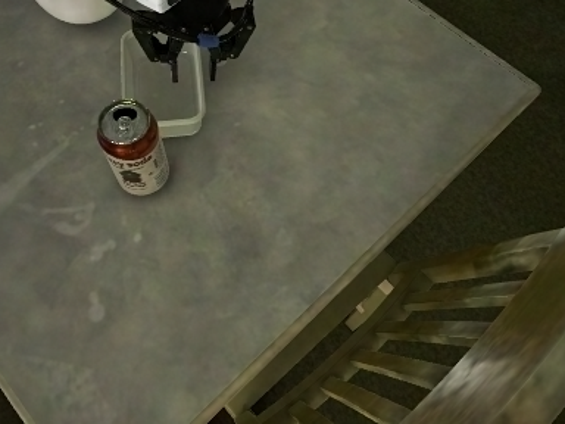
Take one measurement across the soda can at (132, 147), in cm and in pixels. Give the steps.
Physical span ≈ 6.3 cm
Edges: (107, 160), (160, 133)
Apparent span = √((160 − 107)² + (160 − 133)²) = 59 px
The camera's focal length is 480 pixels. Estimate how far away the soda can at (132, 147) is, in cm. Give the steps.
Depth = focal length × physical span ÷ apparent span = 480 × 6.3 ÷ 59 = 51.3 cm
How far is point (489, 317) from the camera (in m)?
1.271
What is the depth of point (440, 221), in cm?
137.6
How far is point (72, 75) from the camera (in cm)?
66.4
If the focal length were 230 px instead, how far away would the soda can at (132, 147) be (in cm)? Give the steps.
Depth = focal length × physical span ÷ apparent span = 230 × 6.3 ÷ 59 = 24.6 cm
